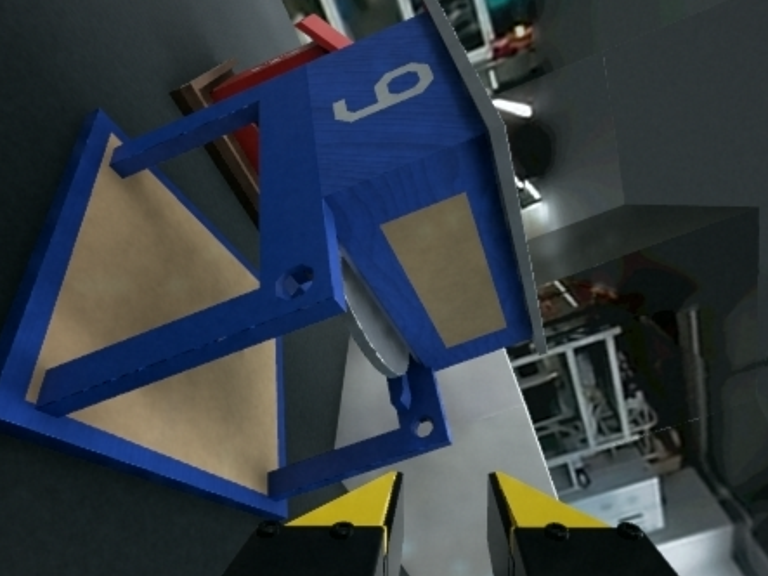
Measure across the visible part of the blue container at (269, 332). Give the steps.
True span ≈ 18.0 cm
Edges: (189, 115), (326, 485)
Apparent span = √((326 - 189)² + (485 - 115)²) = 395 px
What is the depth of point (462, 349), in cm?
24.3
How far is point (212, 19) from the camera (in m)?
0.42
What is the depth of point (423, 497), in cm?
36.3
